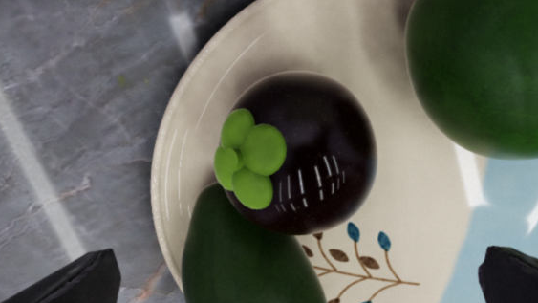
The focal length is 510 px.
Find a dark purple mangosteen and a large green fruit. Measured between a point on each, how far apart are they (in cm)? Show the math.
Dark purple mangosteen: at (265, 163), depth: about 16.9 cm
Large green fruit: at (531, 29), depth: about 15.2 cm
Offset in the image plane: about 9.0 cm
Depth offset = 16.9 - 15.2 = 1.7 cm
Distance = sqrt(offset in the image plane^2 + depth offset^2) = sqrt(9.0^2 + 1.7^2) = 9.2 cm
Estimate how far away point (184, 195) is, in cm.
23.5
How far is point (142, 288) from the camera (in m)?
0.262
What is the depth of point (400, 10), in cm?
21.1
